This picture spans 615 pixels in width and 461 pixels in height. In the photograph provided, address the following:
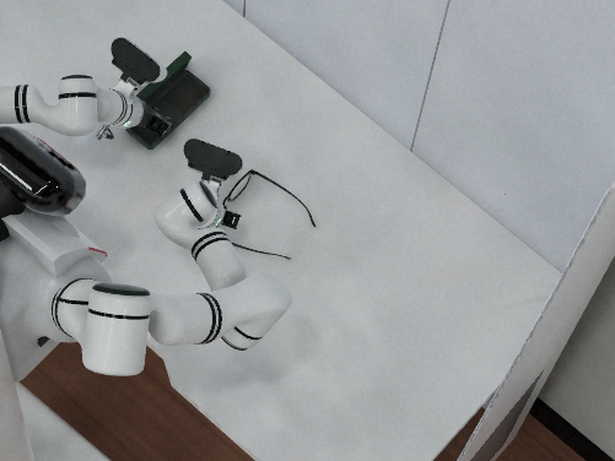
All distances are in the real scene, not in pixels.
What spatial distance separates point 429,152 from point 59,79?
2.199 ft

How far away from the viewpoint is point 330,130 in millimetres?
2956

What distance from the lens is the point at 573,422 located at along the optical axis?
3.444m

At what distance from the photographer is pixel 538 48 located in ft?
7.983

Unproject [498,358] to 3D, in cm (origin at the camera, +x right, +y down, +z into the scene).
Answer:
(32.0, 21.5, 279.1)

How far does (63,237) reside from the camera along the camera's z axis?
7.353ft

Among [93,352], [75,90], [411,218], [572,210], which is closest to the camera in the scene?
[93,352]

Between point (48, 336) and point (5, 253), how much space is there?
134 mm

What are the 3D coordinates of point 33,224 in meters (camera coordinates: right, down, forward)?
(-0.366, -0.007, 2.225)

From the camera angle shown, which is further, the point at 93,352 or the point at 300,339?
the point at 300,339

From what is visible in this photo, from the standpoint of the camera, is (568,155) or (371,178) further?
(371,178)

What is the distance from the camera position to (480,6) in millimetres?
2463

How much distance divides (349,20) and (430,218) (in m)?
0.380

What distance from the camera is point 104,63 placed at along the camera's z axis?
2.983 meters

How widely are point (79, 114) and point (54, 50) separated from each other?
526 mm

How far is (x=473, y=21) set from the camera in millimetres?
2506

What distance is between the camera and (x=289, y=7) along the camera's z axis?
2.899 m

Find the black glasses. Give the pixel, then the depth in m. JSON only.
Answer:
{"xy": [241, 188], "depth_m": 2.868}
